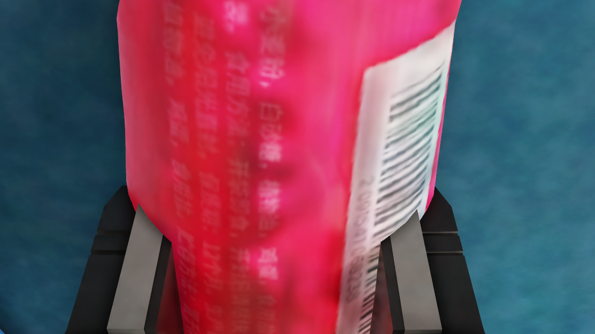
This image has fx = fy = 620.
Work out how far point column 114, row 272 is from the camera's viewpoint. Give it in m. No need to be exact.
It's roughly 0.09 m from the lens.
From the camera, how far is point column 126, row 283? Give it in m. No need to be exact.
0.09 m, roughly.
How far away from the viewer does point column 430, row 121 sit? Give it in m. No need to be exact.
Roughly 0.09 m from the viewpoint.
